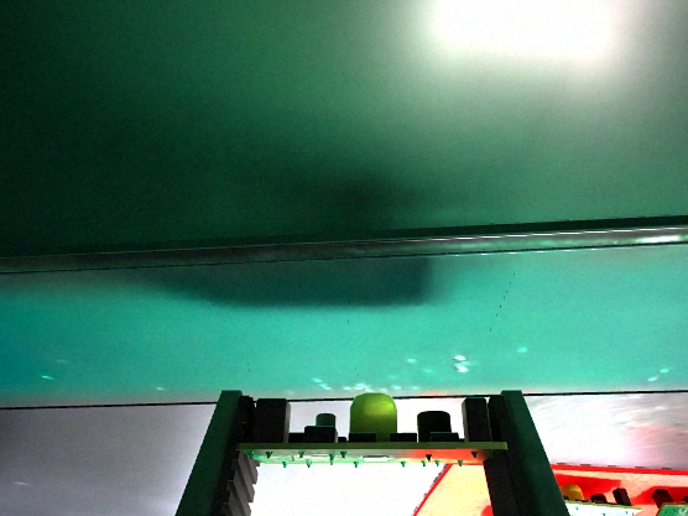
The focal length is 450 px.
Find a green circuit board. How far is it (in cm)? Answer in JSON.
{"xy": [378, 418], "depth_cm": 10.6}
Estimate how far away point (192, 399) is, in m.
0.192
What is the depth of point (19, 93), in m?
0.105
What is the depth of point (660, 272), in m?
0.137
